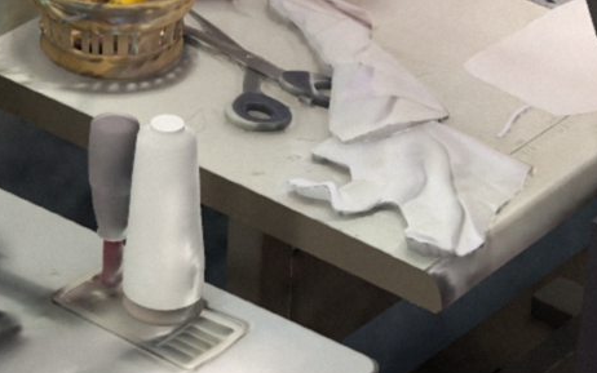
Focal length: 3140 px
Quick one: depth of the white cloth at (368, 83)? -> 2.72m
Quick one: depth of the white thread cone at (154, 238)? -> 2.44m
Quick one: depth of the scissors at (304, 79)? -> 2.75m
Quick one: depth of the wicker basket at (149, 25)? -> 2.72m
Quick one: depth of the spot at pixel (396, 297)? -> 3.06m
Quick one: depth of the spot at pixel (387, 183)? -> 2.60m
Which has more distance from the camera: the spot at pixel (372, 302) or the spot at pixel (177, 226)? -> the spot at pixel (372, 302)
